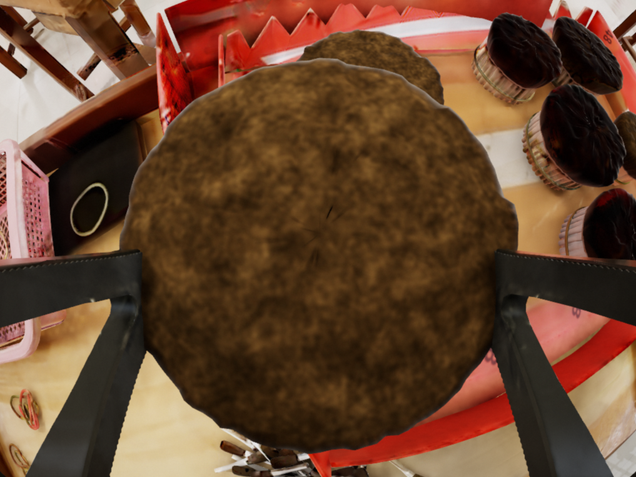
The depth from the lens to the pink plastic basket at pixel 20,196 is 15 centimeters.
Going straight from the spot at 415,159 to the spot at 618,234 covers 16 centimeters.
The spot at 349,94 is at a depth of 7 centimeters.
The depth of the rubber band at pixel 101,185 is 21 centimeters.
